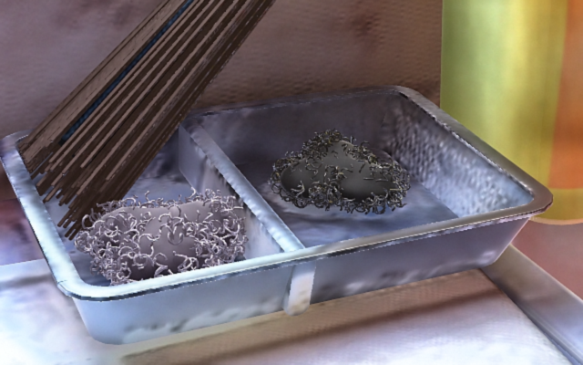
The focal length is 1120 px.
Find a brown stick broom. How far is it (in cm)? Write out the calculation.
Location: (132, 119)
Edge pixels: (107, 55), (178, 126)
Size in the image = sqrt((178 - 107)^2 + (126 - 55)^2) = 100 px
Physical size: about 4.6 cm
Distance = focal length * physical size / size in the image = 1120 * 4.6 / 100 = 51.5 cm
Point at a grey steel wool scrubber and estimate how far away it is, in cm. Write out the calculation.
Location: (168, 227)
Edge pixels: (76, 249), (238, 217)
Size in the image = sqrt((238 - 76)^2 + (249 - 217)^2) = 165 px
Physical size: about 7.0 cm
Distance = focal length * physical size / size in the image = 1120 * 7.0 / 165 = 47.5 cm
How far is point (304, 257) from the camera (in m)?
0.426
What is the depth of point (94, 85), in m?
0.489
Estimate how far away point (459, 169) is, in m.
0.529
